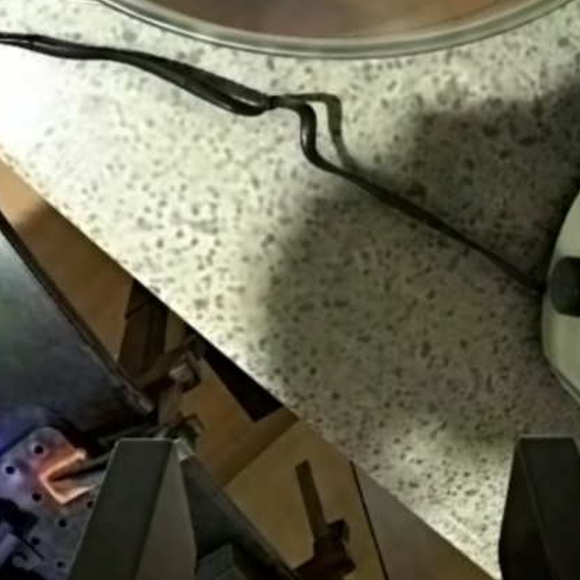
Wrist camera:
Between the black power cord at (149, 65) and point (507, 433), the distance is 27 cm.
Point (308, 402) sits 38 cm from the camera.
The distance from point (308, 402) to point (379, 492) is 61 cm.
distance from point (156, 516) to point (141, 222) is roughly 28 cm
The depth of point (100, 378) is 43 cm.
